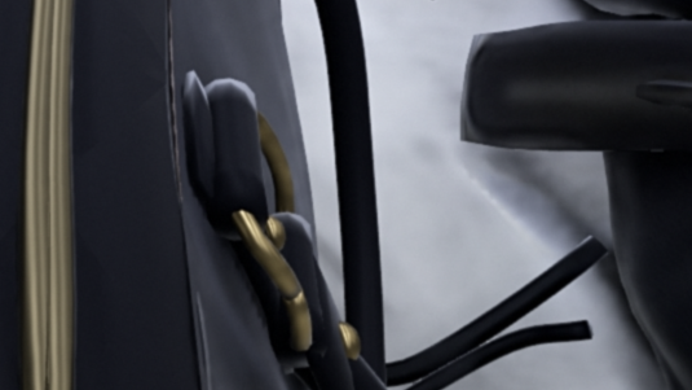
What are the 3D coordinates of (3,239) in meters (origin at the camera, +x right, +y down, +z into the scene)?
(-0.042, 0.005, 0.197)

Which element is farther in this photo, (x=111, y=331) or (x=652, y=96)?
(x=652, y=96)

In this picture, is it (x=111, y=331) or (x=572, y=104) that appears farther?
(x=572, y=104)

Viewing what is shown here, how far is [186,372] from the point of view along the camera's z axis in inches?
7.68

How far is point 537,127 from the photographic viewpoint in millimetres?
473

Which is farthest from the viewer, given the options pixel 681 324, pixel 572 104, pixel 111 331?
pixel 572 104

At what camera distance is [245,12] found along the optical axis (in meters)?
0.325

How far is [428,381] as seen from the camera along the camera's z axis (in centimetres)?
42.7

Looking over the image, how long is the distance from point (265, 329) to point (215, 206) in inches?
1.11

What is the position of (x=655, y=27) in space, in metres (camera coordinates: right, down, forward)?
(0.082, -0.044, 0.442)

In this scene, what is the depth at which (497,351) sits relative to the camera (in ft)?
1.401

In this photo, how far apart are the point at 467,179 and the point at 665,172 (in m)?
0.089

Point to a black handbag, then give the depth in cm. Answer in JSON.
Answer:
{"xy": [40, 188], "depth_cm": 20.3}

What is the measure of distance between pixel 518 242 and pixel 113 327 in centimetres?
31.2

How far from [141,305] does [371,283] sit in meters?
0.222

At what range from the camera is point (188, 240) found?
21.4 cm

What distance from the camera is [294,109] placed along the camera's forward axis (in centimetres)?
38.7

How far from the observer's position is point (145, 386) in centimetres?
18.9
